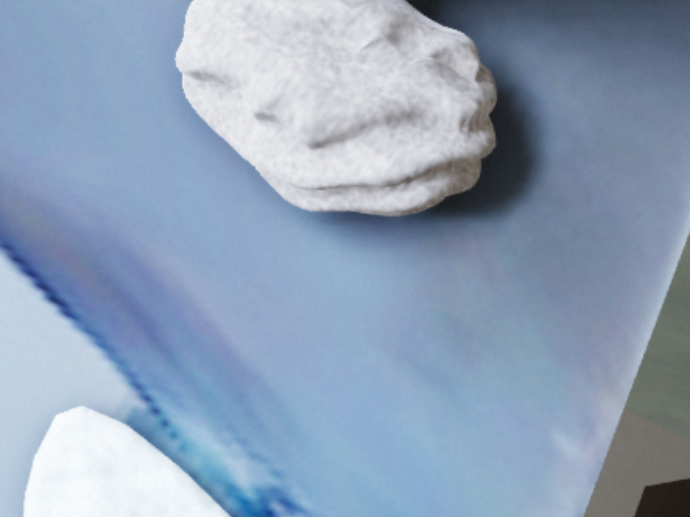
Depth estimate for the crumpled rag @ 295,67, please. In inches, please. 16.2 inches
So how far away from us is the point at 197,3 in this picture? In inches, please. 17.3 inches
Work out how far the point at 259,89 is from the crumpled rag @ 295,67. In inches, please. 0.6 inches
